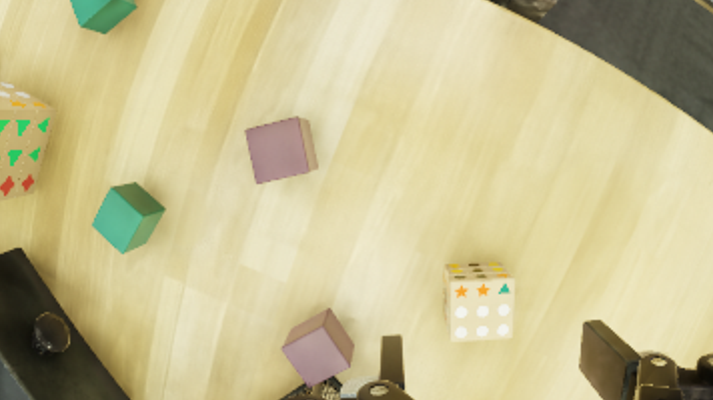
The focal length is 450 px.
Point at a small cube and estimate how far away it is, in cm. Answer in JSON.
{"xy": [481, 317], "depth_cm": 20.2}
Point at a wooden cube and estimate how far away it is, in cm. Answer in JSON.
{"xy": [1, 153], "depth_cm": 16.4}
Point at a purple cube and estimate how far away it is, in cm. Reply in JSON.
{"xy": [315, 341], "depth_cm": 20.7}
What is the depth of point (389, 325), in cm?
23.4
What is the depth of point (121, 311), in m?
0.228
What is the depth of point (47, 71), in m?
0.191
